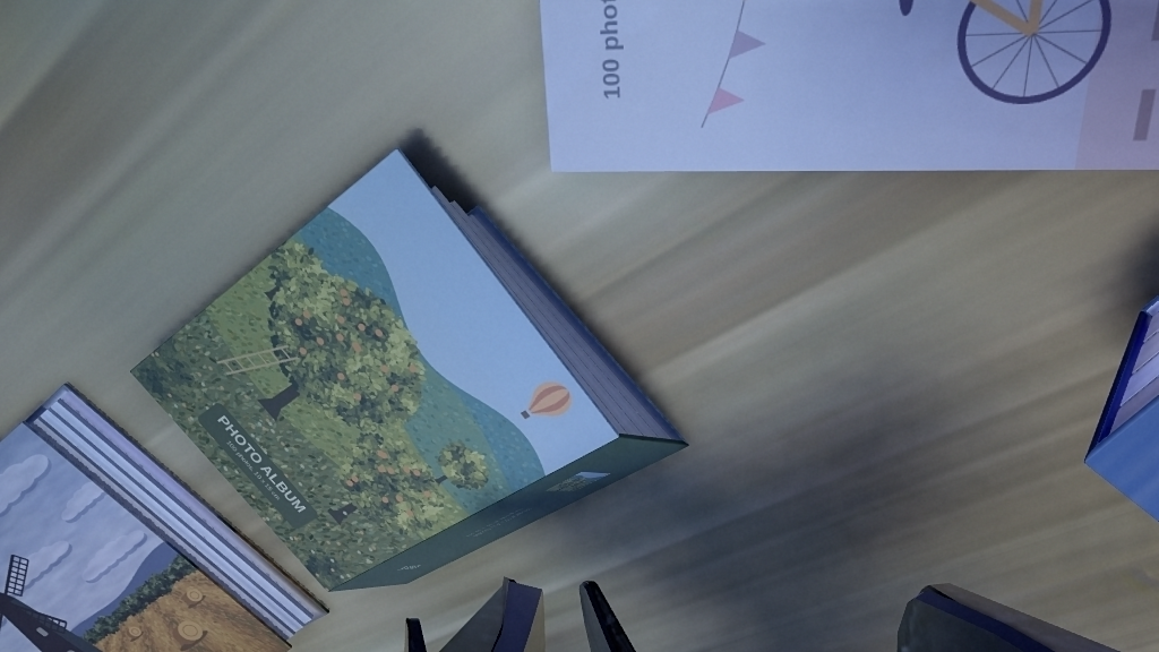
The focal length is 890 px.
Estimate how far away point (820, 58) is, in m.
0.24
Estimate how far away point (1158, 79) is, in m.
0.23
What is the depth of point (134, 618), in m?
0.47
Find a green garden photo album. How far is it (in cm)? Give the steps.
Pixel: (381, 437)
Edge pixels: (272, 252), (516, 529)
Apparent size = sqrt((516 - 272)^2 + (529 - 252)^2) = 369 px
Physical size ≈ 15.8 cm
Distance = focal length * physical size / apparent size = 890 * 15.8 / 369 = 38.1 cm
